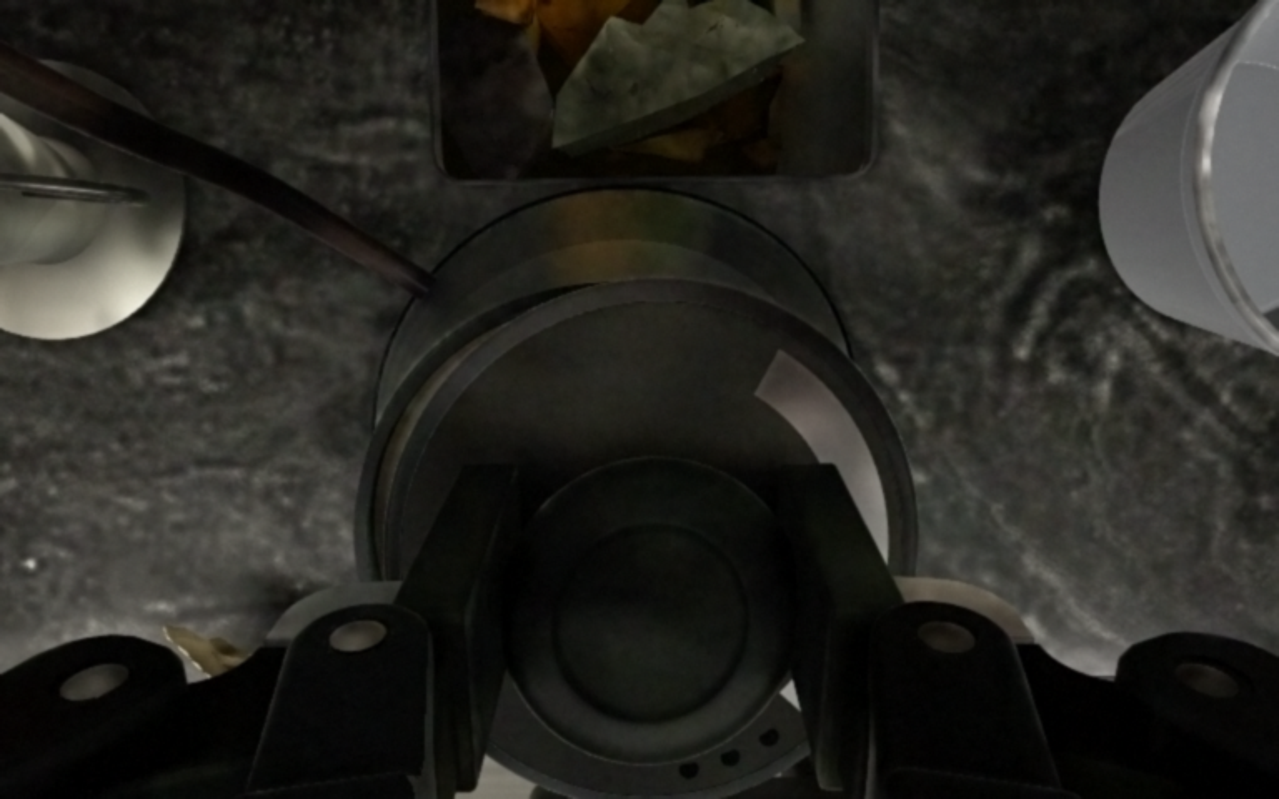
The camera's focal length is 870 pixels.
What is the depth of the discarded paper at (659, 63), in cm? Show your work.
Real size ≈ 12.2 cm
Endpoints: (556, 103), (779, 19)
Size in the image = sqrt((779 - 556)^2 + (103 - 19)^2) = 238 px
Depth = focal length * real size / size in the image = 870 * 12.2 / 238 = 44.6 cm
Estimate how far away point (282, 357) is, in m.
0.30
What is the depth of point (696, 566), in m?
0.10
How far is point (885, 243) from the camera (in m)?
0.30
